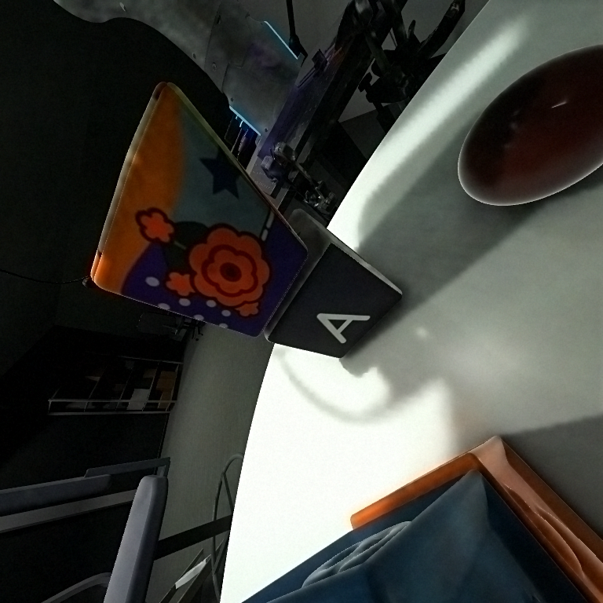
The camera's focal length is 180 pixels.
Please report the distance between the lens and the picture block @ (190, 250).
approximately 73 mm
Please report the distance between the lens and the spot at (564, 275).
approximately 83 mm
Please report the distance between the lens and the dark red fruit @ (534, 160).
approximately 73 mm
Please report the distance between the lens and the spot at (506, 167).
approximately 78 mm
